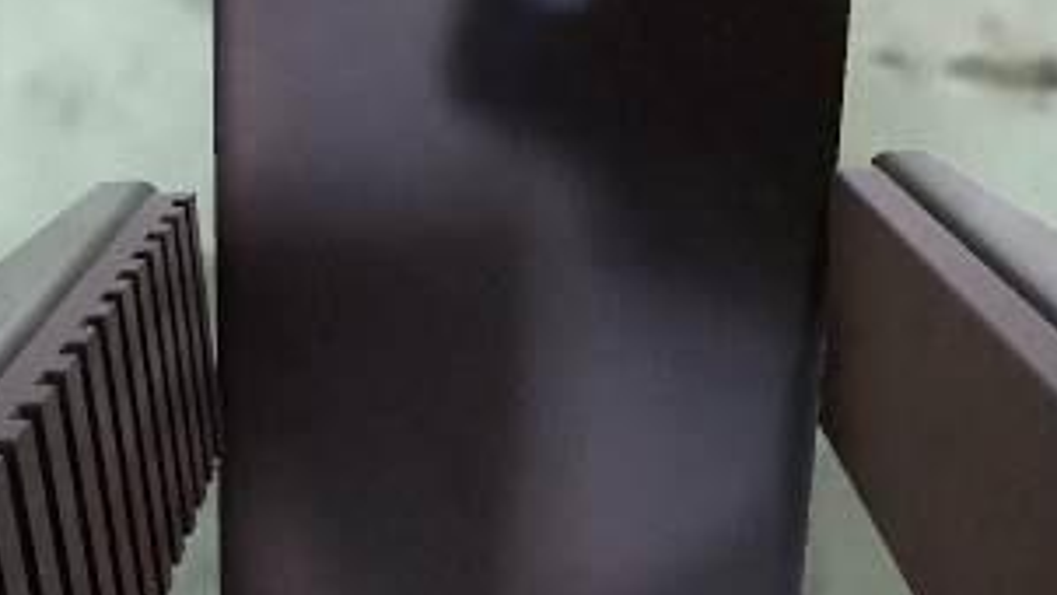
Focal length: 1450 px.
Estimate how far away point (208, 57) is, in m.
0.17
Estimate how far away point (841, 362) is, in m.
0.10
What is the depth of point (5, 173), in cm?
17.5
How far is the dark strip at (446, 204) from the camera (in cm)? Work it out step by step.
Physical size ~ 4.6 cm
Edge pixels: (213, 204), (828, 204)
Size in pixels = 828 - 213 = 615 px
Depth = focal length * physical size / size in pixels = 1450 * 4.6 / 615 = 10.8 cm
